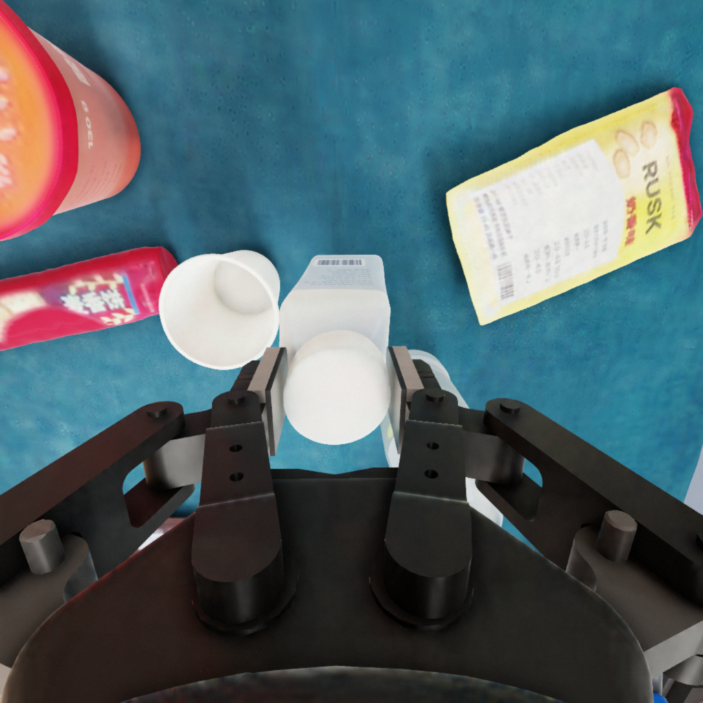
1. i need the depth for the spot at (383, 259)
13.2 inches
2. how far is it the yellow snack bag located at (635, 200) to the spot at (5, 216)
14.4 inches
3. Report the depth value at the yellow snack bag located at (635, 200).
11.3 inches
4. What's the camera's distance to the white cup located at (226, 320)?
12.7 inches
5. Distance of the white cup located at (226, 320) relative to the spot at (484, 331)?
8.2 inches
6. What distance separates the spot at (191, 569) from the spot at (383, 259)?
11.6 inches
7. Of the spot at (484, 331) and the spot at (5, 216), which is a longer way from the camera?
the spot at (484, 331)
8. Estimate the camera's range to the spot at (6, 346).
12.6 inches
